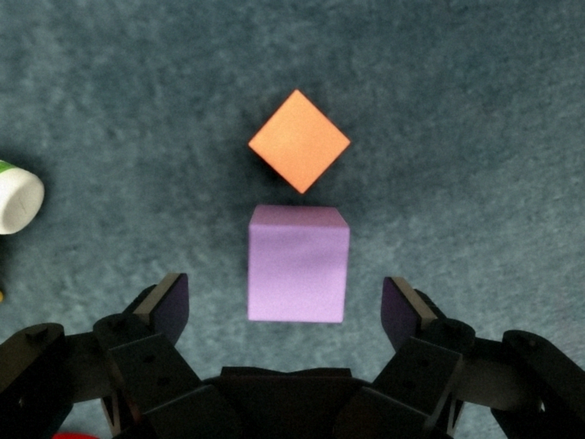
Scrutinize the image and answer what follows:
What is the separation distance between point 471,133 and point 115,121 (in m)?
0.212

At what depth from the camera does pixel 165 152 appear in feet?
0.694

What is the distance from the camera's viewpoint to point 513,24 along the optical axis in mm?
200

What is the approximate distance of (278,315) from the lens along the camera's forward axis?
7.14 inches

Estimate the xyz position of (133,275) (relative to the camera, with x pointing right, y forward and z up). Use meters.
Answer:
(-0.103, 0.229, -0.036)

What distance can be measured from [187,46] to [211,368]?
206mm

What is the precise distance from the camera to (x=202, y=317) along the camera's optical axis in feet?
0.776

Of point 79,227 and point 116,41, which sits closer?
point 116,41

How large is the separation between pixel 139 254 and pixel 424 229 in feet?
0.602

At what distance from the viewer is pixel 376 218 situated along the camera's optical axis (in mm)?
224

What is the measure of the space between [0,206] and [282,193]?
0.149m

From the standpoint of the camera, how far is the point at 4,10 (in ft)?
0.631

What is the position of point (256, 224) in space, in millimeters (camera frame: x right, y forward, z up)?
(-18, 171, -2)

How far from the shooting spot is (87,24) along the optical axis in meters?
0.195

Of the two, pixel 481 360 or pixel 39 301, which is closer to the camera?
pixel 481 360

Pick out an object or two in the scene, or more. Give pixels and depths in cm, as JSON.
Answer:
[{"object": "purple cube", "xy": [295, 273], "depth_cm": 17.6}]

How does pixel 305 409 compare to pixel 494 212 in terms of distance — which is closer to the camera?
pixel 305 409

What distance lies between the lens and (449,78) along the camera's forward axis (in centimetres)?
20.6
